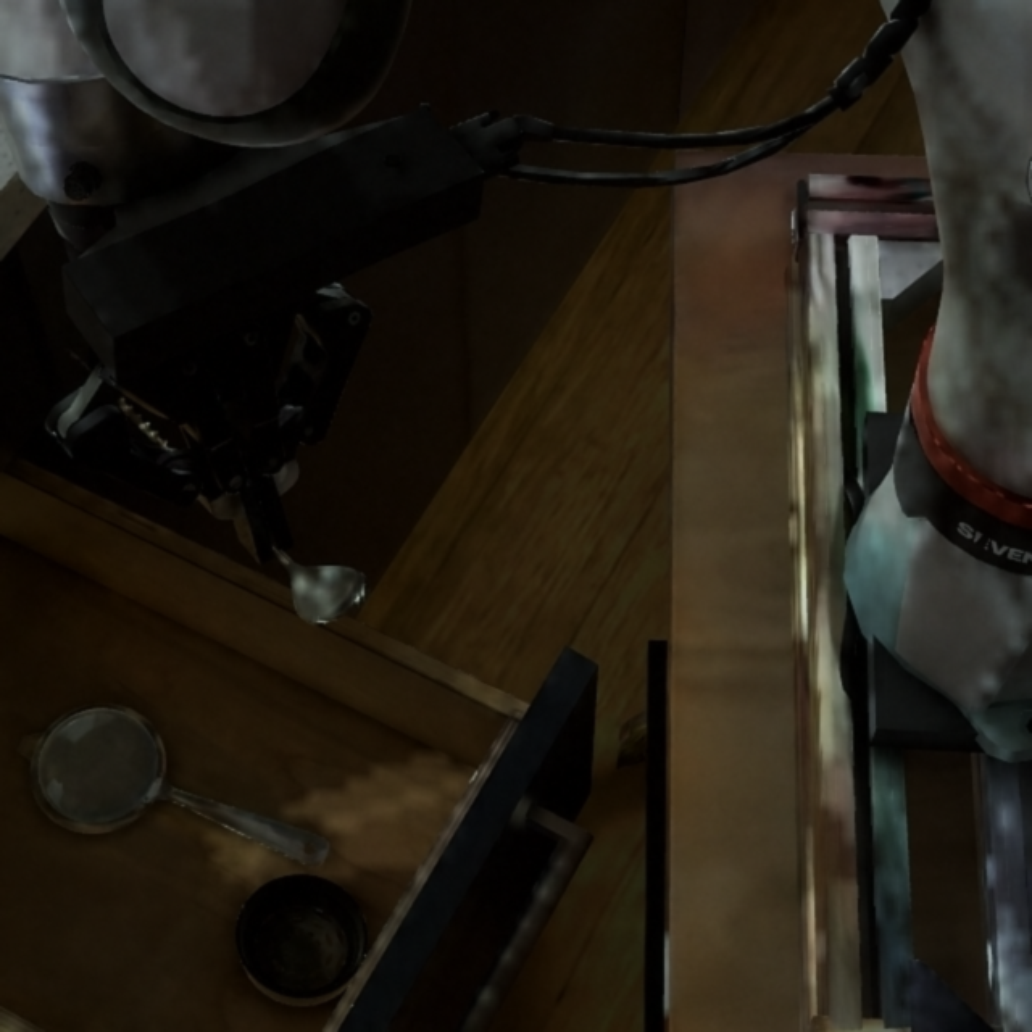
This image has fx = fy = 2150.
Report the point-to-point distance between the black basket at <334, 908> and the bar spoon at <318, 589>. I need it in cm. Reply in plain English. I'd say 33.1 cm.
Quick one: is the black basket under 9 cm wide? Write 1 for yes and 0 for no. 1
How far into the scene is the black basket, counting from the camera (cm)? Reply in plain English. 110.8 cm or so.
